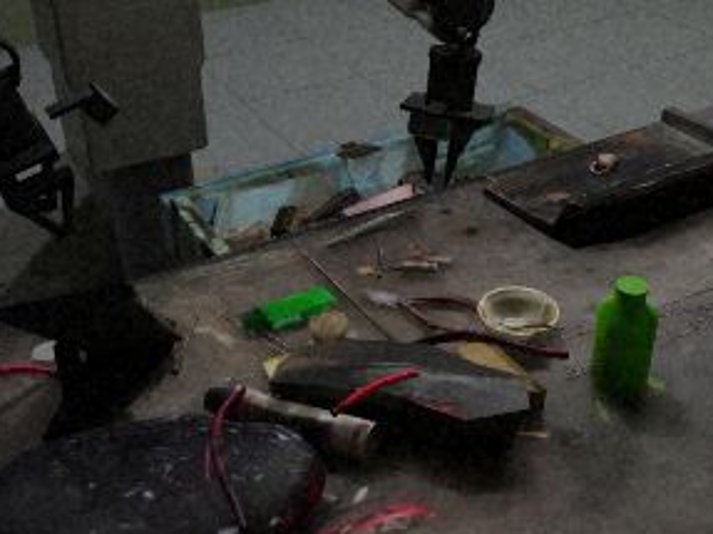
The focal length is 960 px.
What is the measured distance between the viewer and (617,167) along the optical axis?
1.025 metres

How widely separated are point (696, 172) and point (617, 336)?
12.16 inches

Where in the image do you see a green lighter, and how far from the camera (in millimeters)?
[272, 311], 841 millimeters

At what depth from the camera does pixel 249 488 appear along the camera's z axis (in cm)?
63.9

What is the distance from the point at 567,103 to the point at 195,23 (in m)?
1.846

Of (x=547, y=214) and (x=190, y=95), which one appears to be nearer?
(x=547, y=214)

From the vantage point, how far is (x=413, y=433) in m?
0.714

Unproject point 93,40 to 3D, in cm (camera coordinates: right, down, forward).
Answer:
(-32.4, -28.0, 118.0)

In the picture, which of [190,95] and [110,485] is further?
[190,95]

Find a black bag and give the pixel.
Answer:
(70, 500)

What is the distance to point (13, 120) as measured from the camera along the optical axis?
89.8 centimetres

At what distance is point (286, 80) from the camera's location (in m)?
3.052

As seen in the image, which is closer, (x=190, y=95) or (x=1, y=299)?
(x=190, y=95)

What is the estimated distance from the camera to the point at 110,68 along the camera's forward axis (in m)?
1.208

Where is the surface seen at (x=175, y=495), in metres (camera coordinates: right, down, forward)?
(-0.116, 0.146, 0.631)

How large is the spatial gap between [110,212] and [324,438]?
750 mm

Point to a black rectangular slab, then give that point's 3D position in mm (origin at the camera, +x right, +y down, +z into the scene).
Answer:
(612, 209), at (249, -56, 919)

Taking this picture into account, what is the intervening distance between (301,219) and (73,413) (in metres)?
0.474

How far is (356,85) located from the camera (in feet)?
9.863

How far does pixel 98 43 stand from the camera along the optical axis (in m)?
1.185
